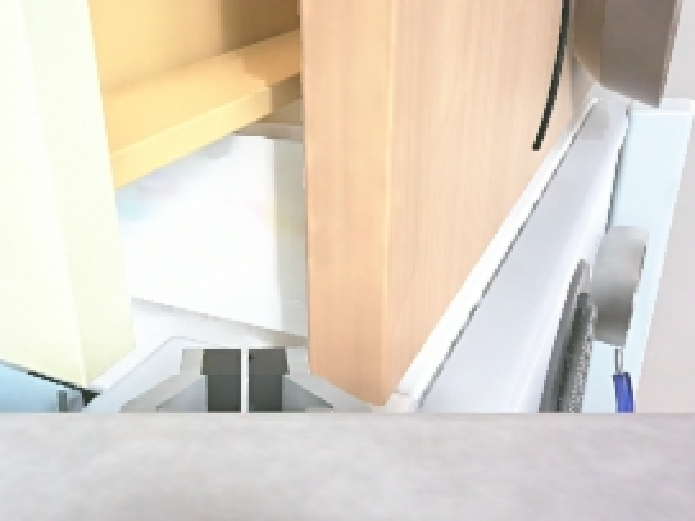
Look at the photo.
Question: Are the camera and the small pan near [611, 301] separated by more than 100 cm? Yes or no?
Answer: no

Question: what is distance of point [147, 327] to the camera
Use centimeters. Just the number.
Answer: 33.0

Question: Based on this photo, what's the distance between the small pan near [611, 301] and point [278, 422] in centimeters? Just the number.
Answer: 53.6

Question: If I'm looking through this camera, how far away is point [270, 57] in centimeters? Just the number.
Answer: 30.6

Question: Check which of point [524, 119] and point [224, 327] is farther from the camera.
Answer: point [524, 119]

Question: Camera-to-point [278, 422] range in centimeters? Just the number.
Answer: 13.1

